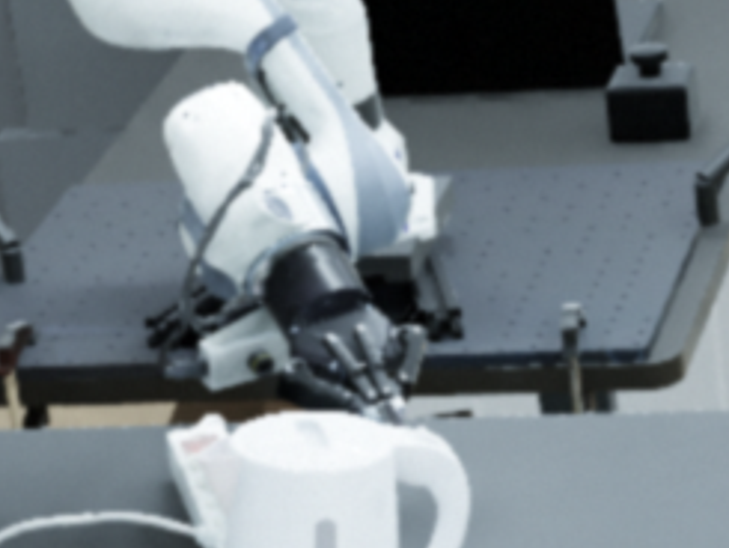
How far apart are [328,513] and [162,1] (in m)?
0.510

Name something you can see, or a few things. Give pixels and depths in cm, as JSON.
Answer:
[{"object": "black box", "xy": [644, 105], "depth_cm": 468.1}]

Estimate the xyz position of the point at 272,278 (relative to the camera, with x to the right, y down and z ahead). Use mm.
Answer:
(-70, 3, 3671)

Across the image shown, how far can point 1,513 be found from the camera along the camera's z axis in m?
3.968

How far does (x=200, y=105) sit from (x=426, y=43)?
3.790 ft

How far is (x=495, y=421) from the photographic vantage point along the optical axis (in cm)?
402.7

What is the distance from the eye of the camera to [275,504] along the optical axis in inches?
138.00

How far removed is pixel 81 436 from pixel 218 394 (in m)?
0.177

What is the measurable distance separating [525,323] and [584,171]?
0.402 meters

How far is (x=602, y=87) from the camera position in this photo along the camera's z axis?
15.998 ft

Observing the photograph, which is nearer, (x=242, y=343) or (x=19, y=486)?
(x=242, y=343)

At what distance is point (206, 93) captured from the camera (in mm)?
3756

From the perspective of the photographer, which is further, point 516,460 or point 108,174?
point 108,174

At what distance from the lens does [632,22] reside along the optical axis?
5.022 metres

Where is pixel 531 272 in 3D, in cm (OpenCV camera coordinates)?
(15.1, -0.1, 435.2)

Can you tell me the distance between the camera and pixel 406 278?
14.017 feet

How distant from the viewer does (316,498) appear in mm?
3498
